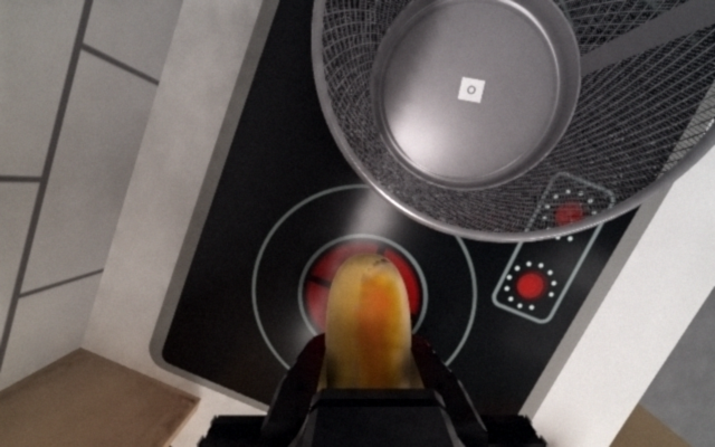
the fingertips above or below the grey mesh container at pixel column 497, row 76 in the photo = below
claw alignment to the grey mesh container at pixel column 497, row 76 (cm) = right: 6.0 and up: 12.9
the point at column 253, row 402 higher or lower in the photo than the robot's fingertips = lower
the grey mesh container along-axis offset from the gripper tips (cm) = 1.5
